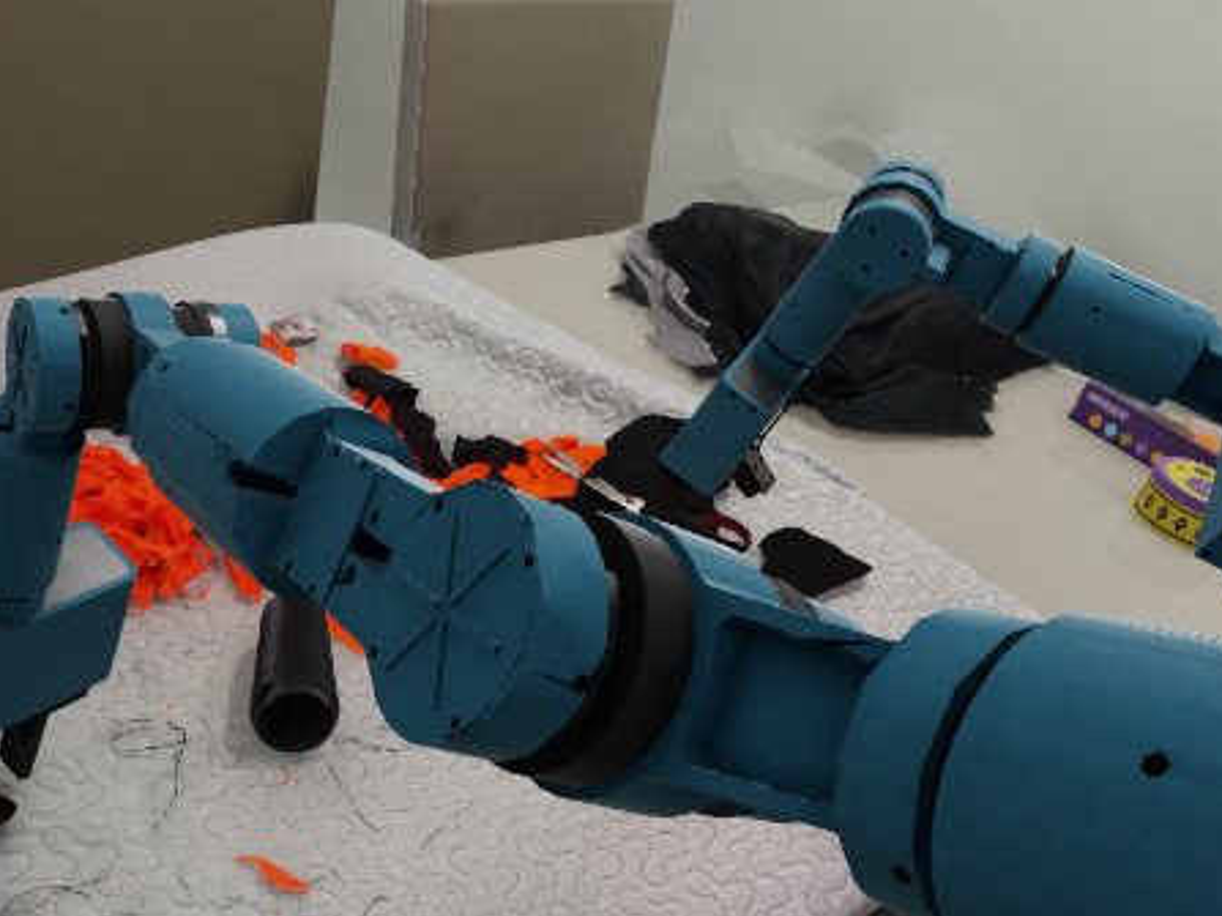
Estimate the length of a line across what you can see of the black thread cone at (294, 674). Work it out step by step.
Actual size ≈ 5.1 cm
Opposite edges: (254, 674), (335, 674)
Apparent size = 335 - 254 = 81 px
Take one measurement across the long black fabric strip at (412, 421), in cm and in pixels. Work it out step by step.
Actual size ≈ 10.6 cm
Opposite edges: (359, 363), (445, 457)
Apparent size = √((445 - 359)² + (457 - 363)²) = 127 px
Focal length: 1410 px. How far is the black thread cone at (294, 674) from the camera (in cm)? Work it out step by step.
Depth = focal length × actual size / apparent size = 1410 × 5.1 / 81 = 88.8 cm
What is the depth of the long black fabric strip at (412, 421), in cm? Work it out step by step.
Depth = focal length × actual size / apparent size = 1410 × 10.6 / 127 = 117.7 cm
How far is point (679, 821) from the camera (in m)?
0.92
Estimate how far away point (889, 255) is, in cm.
87.5
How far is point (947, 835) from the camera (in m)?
0.29
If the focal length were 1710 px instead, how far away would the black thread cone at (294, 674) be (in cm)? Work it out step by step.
Depth = focal length × actual size / apparent size = 1710 × 5.1 / 81 = 107.7 cm
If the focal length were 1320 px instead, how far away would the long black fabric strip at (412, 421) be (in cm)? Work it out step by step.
Depth = focal length × actual size / apparent size = 1320 × 10.6 / 127 = 110.2 cm
